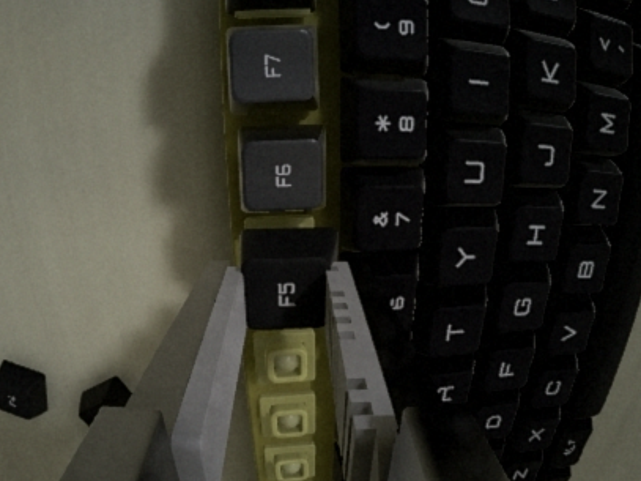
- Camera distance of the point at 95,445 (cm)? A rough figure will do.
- 3 cm
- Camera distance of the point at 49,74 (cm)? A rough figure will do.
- 10 cm
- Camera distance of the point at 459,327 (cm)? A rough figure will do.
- 10 cm
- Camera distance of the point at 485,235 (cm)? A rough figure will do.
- 9 cm
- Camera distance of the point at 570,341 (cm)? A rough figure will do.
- 11 cm
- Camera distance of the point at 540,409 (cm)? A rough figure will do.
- 12 cm
